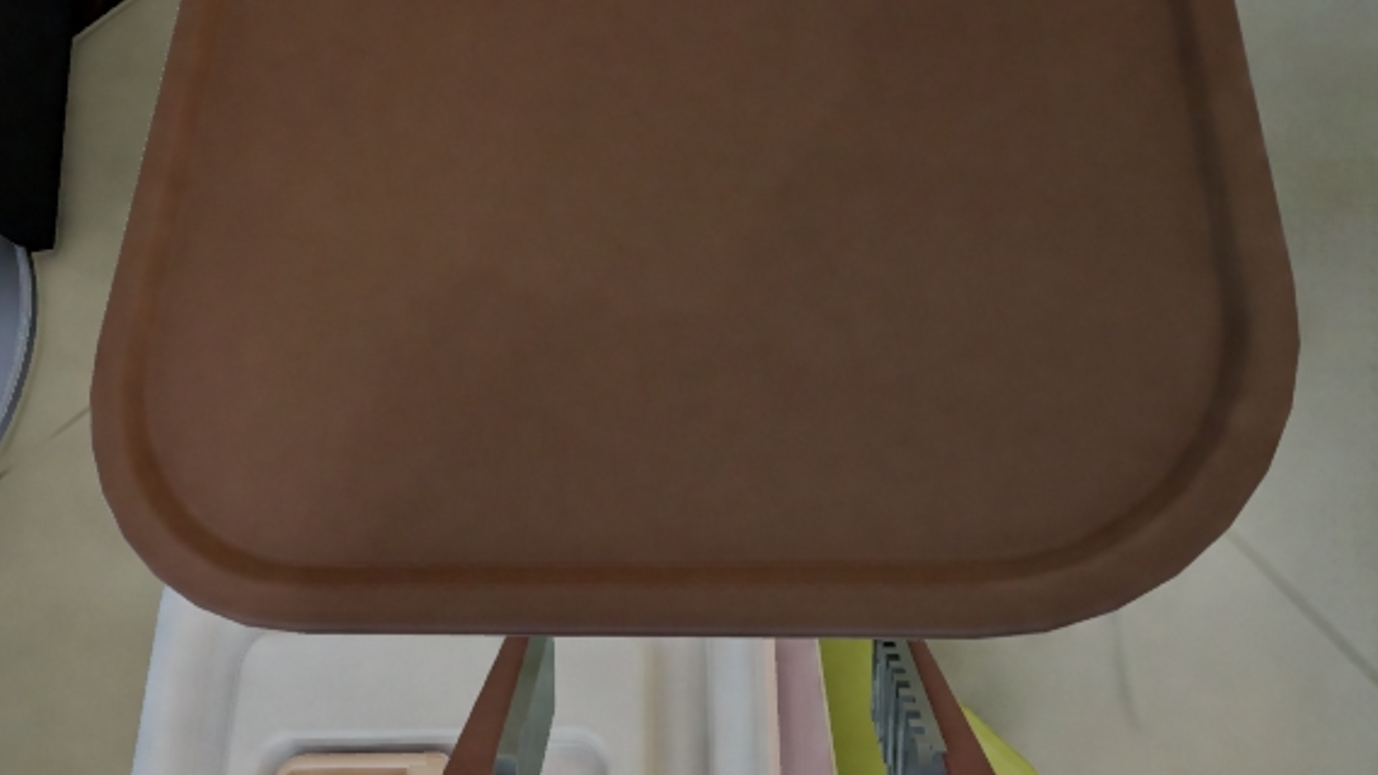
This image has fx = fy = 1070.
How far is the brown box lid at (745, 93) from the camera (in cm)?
17.0
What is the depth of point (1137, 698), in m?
0.577
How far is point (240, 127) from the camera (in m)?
0.182
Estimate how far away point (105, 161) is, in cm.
86.7
